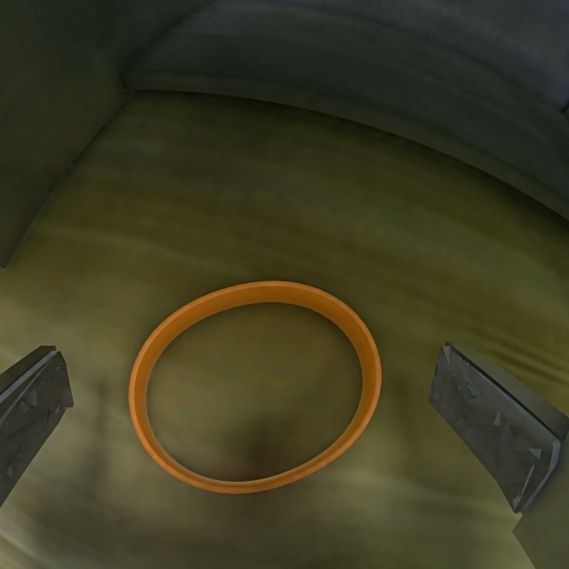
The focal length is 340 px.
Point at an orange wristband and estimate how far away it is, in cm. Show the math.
Pixel: (137, 411)
Edge pixels: (222, 289), (287, 483)
Apparent size = sqrt((287 - 222)^2 + (483 - 289)^2) = 205 px
Physical size ≈ 5.7 cm
Distance from the camera = focal length * physical size / apparent size = 340 * 5.7 / 205 = 9.5 cm
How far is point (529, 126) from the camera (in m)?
0.130
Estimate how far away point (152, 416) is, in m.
0.096
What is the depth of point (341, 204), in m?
0.123
